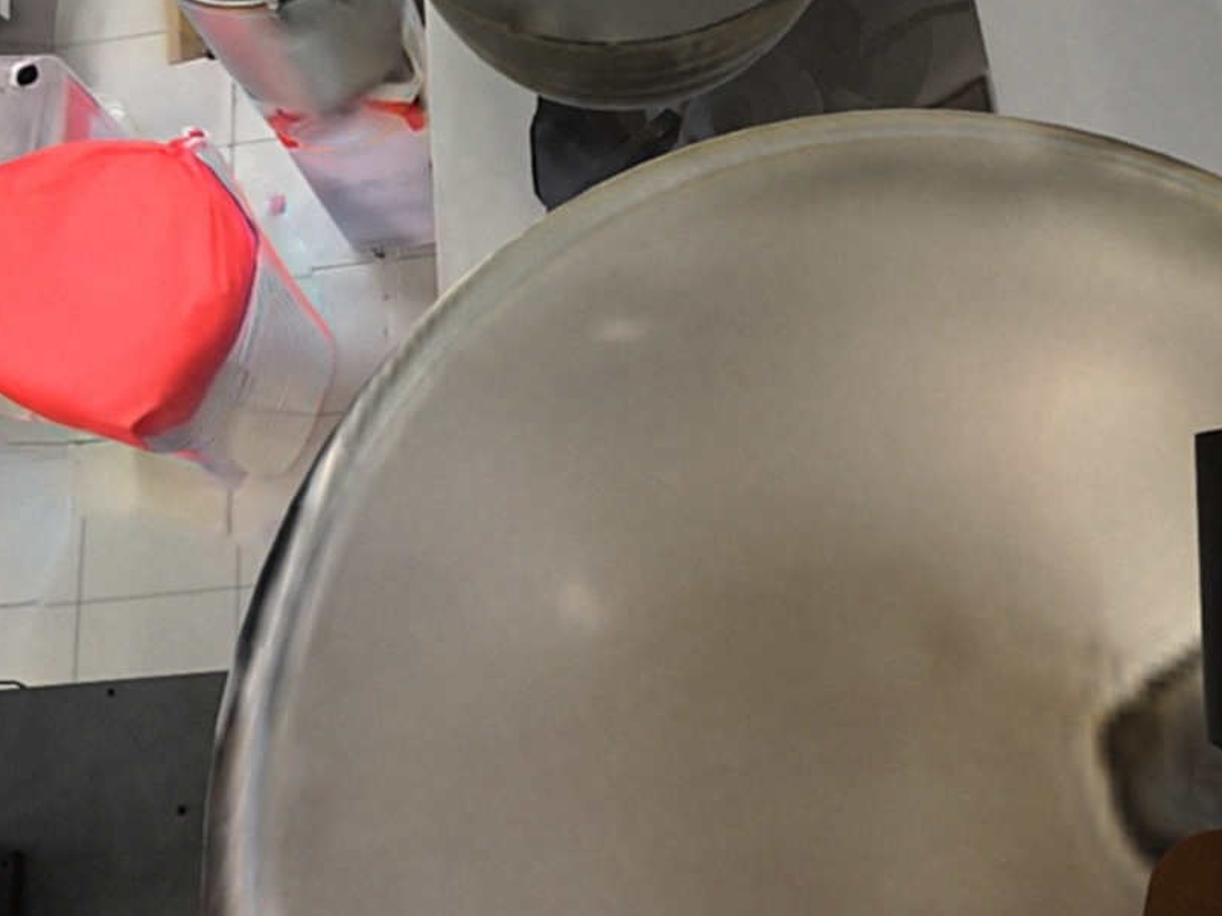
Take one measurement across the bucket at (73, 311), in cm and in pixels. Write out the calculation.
Actual span ≈ 40.8 cm
Edge pixels: (96, 436), (170, 140)
Apparent span = √((170 - 96)² + (436 - 140)²) = 305 px
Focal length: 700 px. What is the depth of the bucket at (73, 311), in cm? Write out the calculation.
Depth = focal length × actual span / apparent span = 700 × 40.8 / 305 = 93.6 cm
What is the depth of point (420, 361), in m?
0.13
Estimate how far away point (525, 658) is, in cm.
10.4
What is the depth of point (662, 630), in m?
0.10
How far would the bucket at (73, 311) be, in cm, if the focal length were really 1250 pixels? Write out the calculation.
Depth = focal length × actual span / apparent span = 1250 × 40.8 / 305 = 167.2 cm
